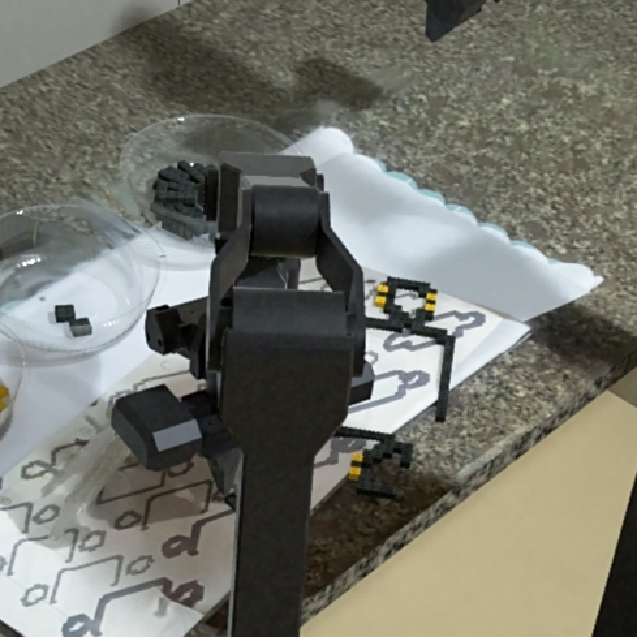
Kindly provide the distance between the spot at pixel (326, 100) and the clear bowl @ (35, 274). -> about 0.39 m
Quick one: depth of the clear bowl @ (35, 274)? -> about 1.63 m
Compare the depth of the spot at pixel (173, 315) and the spot at pixel (575, 7); which is closer to the camera? -> the spot at pixel (173, 315)
Given the spot at pixel (571, 51) and the spot at pixel (327, 463), return the one closer to the camera. -> the spot at pixel (327, 463)
Depth of the spot at pixel (245, 450) from the viewer? -> about 1.04 m
What is the distance between the spot at pixel (571, 51) and the spot at pixel (51, 625), measured point to point? -> about 0.94 m
